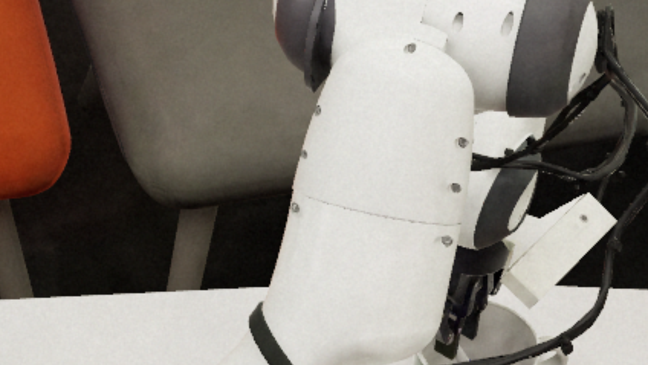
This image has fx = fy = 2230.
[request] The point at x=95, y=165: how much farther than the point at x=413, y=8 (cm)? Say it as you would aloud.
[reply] One hundred eighty-seven centimetres
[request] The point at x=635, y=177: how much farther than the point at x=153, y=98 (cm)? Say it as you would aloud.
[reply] Sixty-two centimetres
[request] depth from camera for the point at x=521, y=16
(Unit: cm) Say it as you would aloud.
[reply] One hundred forty-four centimetres
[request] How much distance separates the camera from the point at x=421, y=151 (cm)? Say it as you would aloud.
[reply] One hundred thirty-eight centimetres
